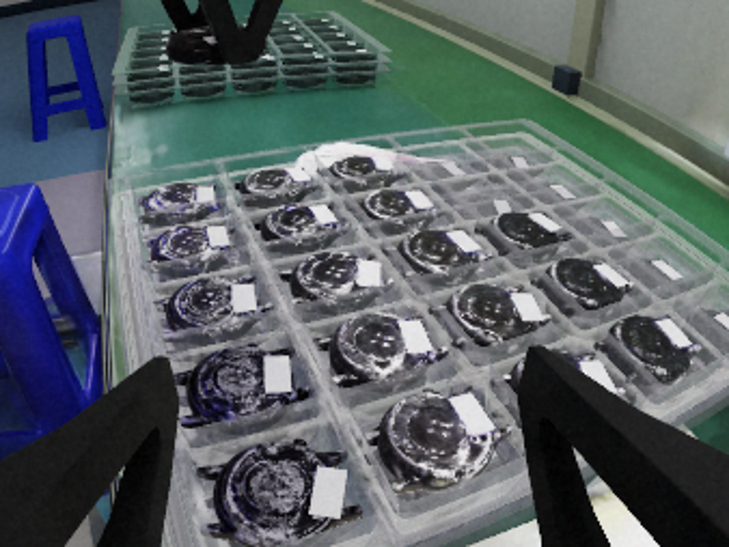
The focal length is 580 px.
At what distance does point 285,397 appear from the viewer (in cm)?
22.4

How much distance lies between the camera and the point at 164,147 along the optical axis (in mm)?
530

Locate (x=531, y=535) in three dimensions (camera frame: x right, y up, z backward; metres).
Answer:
(0.072, -0.112, -0.224)

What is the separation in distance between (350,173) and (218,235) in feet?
0.36

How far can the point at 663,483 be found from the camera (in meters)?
0.06

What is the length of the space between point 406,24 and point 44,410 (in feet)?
3.15

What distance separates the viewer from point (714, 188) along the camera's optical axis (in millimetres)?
521

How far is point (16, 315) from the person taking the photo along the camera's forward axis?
0.74m

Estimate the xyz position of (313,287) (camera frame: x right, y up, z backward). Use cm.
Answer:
(-2.4, -0.7, -28.0)

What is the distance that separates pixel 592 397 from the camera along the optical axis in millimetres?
86

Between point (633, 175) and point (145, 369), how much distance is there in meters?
0.55

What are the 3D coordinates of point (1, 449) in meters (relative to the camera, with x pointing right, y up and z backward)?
(-0.636, -0.317, -0.851)

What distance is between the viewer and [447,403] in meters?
0.22

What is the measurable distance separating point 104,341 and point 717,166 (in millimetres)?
595

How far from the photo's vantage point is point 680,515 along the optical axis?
58mm

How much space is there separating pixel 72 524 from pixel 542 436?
0.270 ft

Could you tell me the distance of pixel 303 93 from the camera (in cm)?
66.6

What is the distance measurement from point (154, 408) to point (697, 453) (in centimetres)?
9.0
